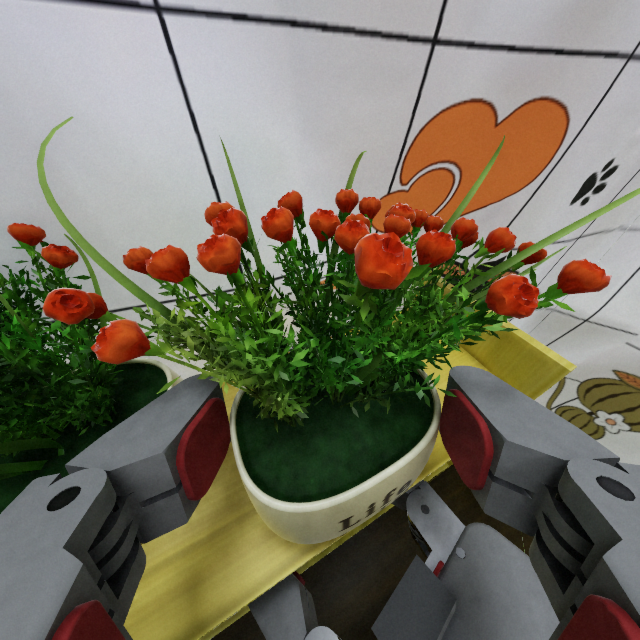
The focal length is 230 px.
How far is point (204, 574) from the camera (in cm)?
12.1
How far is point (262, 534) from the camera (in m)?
0.133
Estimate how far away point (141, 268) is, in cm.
7.1
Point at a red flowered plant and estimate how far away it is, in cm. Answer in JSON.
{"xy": [292, 434], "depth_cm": 10.8}
